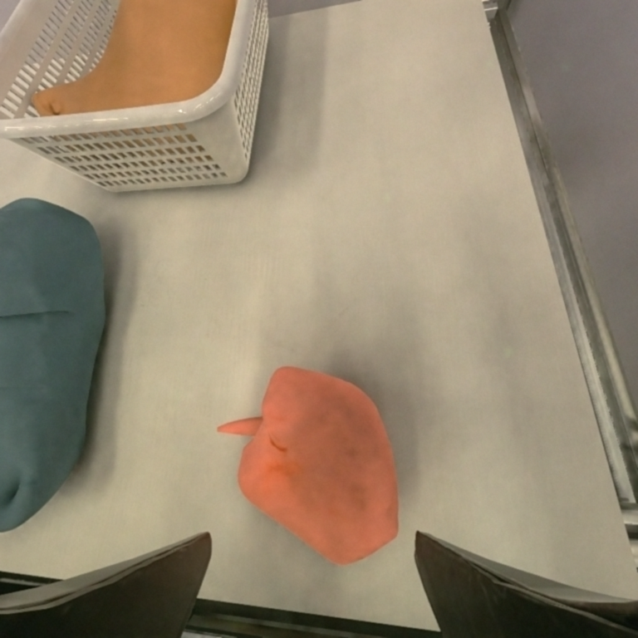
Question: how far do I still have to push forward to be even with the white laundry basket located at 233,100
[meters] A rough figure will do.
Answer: 0.16 meters.

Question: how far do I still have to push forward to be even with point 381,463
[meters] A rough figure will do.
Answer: 0.04 meters.

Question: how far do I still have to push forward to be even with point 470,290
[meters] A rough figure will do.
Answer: 0.14 meters.

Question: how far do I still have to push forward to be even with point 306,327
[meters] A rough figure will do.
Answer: 0.15 meters.

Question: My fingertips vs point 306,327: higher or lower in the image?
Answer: Lower.

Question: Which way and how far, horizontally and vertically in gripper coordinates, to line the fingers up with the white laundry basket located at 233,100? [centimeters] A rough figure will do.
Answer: 7 centimeters left; 25 centimeters up.

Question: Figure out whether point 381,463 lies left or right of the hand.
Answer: Right.

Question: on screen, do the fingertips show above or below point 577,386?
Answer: Below.

